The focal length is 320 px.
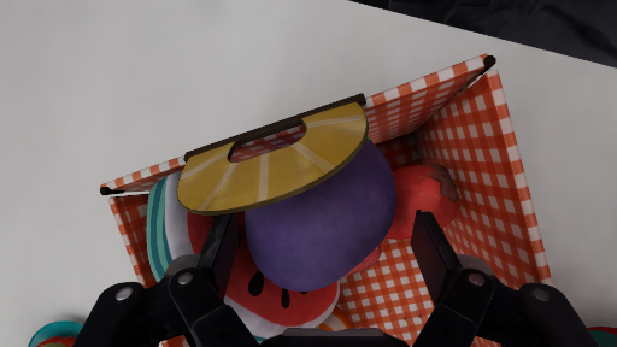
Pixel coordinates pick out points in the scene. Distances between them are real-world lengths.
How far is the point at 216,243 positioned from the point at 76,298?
0.259 m

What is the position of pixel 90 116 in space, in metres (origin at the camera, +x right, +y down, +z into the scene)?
(-0.179, -0.047, 0.264)

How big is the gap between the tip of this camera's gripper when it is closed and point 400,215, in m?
0.040

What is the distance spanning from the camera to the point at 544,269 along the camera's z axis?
12.3 centimetres

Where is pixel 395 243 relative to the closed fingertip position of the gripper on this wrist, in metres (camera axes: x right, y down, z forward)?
(0.053, 0.030, 0.058)

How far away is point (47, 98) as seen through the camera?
10.60 inches

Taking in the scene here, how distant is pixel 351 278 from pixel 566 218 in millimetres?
147

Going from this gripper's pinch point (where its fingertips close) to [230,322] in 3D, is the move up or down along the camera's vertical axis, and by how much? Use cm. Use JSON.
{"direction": "down", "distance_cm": 2.3}

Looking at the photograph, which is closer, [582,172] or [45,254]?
[582,172]

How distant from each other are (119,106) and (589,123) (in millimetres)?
332

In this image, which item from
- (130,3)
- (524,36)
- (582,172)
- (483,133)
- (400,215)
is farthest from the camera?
(524,36)

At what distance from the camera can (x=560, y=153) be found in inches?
8.05

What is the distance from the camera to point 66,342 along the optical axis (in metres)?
0.283

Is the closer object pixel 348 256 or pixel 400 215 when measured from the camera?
pixel 348 256

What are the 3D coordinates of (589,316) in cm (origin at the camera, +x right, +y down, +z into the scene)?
(18.9, 9.6, 21.6)

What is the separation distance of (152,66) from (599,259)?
0.342 meters

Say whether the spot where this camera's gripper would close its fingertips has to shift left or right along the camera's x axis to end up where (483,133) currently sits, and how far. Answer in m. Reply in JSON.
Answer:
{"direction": "right", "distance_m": 0.063}

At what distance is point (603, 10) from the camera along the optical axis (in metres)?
0.815

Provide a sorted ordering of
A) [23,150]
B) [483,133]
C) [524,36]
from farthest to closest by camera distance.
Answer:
[524,36]
[23,150]
[483,133]

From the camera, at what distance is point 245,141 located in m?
0.137

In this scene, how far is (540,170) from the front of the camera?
0.208m

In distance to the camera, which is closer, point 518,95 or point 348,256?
point 348,256

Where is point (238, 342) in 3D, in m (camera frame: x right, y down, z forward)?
(-0.019, 0.045, 0.085)

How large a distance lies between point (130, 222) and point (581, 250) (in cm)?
27.4

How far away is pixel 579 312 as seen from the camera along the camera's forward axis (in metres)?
0.217

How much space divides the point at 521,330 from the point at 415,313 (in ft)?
0.437

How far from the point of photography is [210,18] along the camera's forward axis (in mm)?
233
